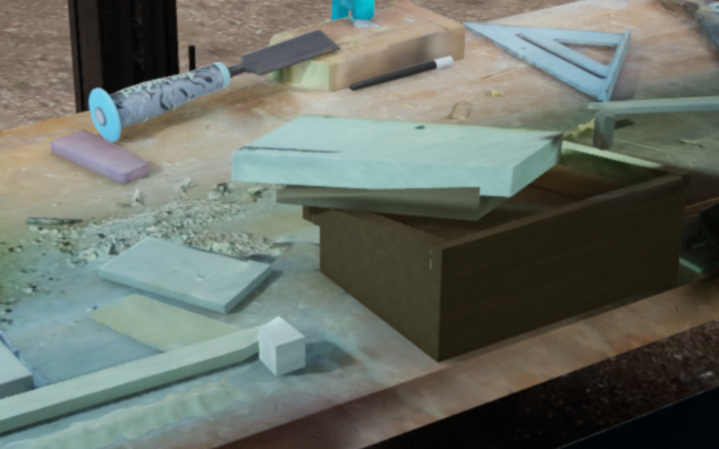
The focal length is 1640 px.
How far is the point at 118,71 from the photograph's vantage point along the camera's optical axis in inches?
97.02

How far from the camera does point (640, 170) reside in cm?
127.4

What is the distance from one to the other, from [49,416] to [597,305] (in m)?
0.417

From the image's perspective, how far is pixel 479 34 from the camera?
1759 mm

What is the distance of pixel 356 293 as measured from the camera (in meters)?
1.243

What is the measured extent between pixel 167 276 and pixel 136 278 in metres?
0.023

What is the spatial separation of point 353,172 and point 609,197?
0.190 meters

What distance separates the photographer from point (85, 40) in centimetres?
246.1

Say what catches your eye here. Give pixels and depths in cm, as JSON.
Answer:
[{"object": "grey board", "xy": [188, 270], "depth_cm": 126.9}, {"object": "long white strip", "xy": [170, 364], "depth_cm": 114.2}, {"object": "wood chisel", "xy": [130, 108], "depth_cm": 149.1}, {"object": "pale board", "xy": [305, 150], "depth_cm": 124.0}]

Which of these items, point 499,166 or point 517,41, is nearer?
point 499,166

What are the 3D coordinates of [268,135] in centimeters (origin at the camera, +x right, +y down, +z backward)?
(-7.1, -7.0, -128.3)

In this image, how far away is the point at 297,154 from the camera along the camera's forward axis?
123.1 centimetres

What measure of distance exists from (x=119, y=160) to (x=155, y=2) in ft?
3.490

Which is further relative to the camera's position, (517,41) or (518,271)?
(517,41)

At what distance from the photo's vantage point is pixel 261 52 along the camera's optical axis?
1592 millimetres

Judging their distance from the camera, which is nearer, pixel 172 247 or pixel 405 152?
pixel 405 152

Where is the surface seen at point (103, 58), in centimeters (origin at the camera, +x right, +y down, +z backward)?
(-37.3, -24.2, -239.5)

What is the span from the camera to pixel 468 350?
46.40 inches
